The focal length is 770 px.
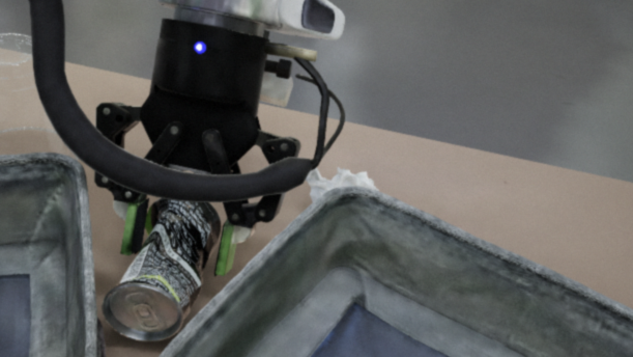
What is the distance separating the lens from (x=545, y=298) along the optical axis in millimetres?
492

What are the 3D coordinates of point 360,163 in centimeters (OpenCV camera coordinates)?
(4.0, -1.4, 71.5)

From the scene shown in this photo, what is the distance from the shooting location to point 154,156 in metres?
0.527

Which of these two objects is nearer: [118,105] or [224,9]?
[224,9]

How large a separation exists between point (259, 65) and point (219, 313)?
175 millimetres

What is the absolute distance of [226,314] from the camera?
44.2cm

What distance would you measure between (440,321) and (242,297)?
0.157m

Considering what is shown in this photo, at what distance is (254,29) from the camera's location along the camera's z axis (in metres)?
0.517

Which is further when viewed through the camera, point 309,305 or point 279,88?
point 279,88

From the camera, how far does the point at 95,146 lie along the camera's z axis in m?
0.474

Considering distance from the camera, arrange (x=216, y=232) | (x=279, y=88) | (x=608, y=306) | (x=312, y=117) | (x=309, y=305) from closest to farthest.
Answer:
(x=608, y=306), (x=309, y=305), (x=216, y=232), (x=279, y=88), (x=312, y=117)

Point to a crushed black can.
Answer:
[175,275]

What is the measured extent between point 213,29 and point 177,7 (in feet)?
0.126

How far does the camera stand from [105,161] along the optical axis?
0.474m

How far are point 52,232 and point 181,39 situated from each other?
0.175 m

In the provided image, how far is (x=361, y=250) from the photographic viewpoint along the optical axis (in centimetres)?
55.0

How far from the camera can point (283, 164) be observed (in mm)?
509

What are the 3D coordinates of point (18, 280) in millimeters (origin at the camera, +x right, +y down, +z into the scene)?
(-208, 71, 538)
